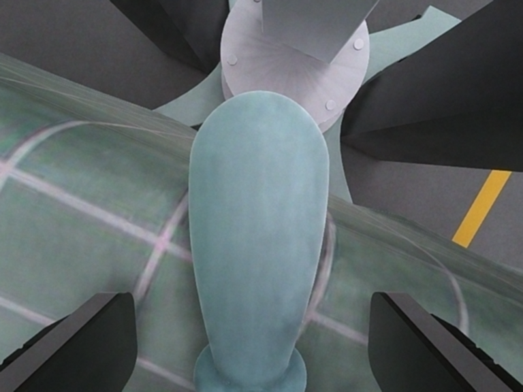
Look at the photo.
Operator: sideways + vertical offset from gripper axis to the spot at pixel (193, 344)
Robot: 0.019 metres to the left, 0.014 metres down
Operator: Say which of the spot at pixel (52, 94) and the spot at pixel (327, 379) is closer to the gripper's fingertips.
Robot: the spot at pixel (327, 379)
Operator: How much further along its pointing direction must the tool tip go to reach the level of the spot at pixel (193, 344)?
Robot: 0.014 metres
